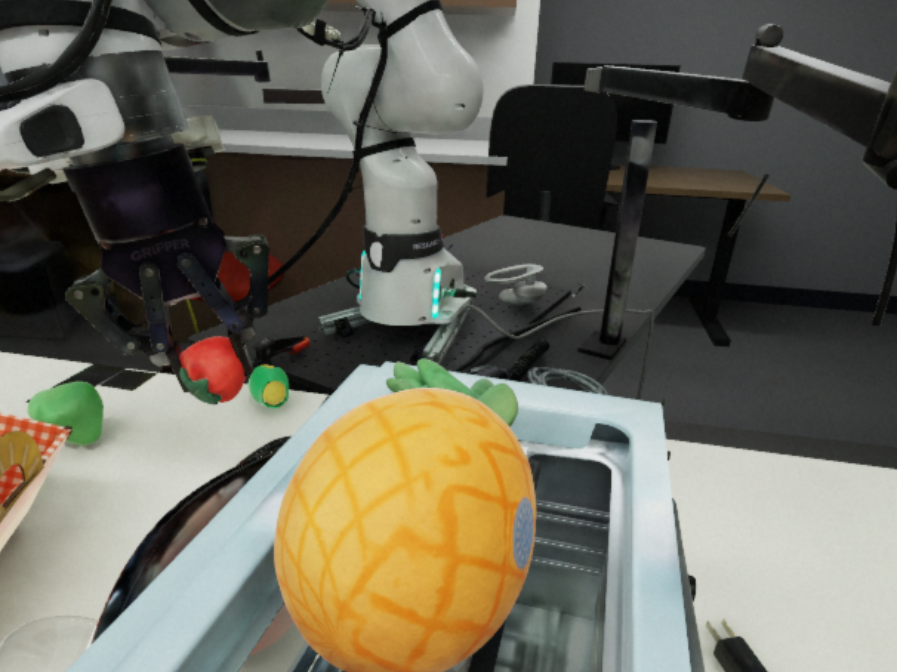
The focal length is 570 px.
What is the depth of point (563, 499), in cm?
33.9
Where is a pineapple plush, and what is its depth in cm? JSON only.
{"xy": [392, 505], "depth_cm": 14.9}
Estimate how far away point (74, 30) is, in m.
0.310
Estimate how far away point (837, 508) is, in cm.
55.2
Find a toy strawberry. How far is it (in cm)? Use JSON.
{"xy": [205, 379], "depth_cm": 42.6}
